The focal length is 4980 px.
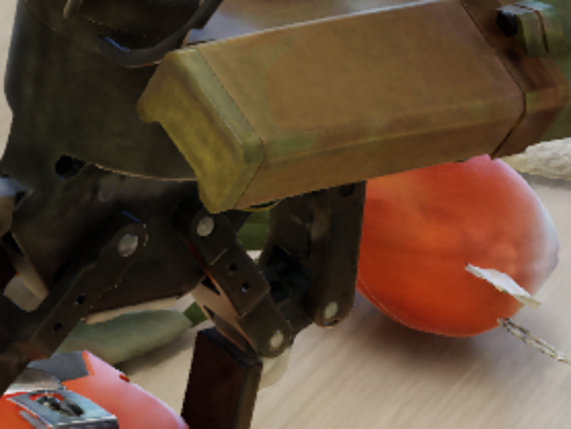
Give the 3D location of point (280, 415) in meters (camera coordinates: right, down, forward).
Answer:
(-0.001, 0.058, 1.431)

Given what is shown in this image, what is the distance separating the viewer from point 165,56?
1170 mm

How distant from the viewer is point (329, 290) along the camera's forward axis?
133.0 centimetres

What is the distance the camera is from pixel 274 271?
1.339 metres

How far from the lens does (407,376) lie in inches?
57.74

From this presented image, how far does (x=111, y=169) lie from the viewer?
4.076 feet

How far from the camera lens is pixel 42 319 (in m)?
1.261

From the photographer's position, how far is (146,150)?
123.7 cm

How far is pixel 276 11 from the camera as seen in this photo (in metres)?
1.208

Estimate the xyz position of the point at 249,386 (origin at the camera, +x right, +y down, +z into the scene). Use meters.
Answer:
(-0.010, 0.046, 1.332)

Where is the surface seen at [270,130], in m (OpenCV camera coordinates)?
(-0.004, -0.020, 1.159)

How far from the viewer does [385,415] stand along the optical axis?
144.0 centimetres
